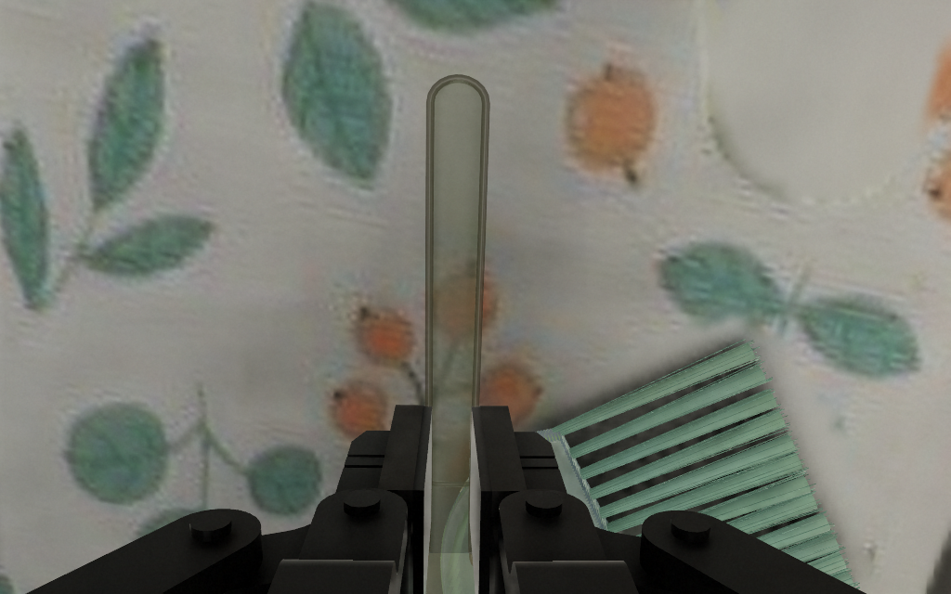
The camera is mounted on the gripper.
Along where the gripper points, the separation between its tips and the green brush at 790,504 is 7.6 centimetres.
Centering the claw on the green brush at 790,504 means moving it 9.6 centimetres to the right and 4.7 centimetres down.
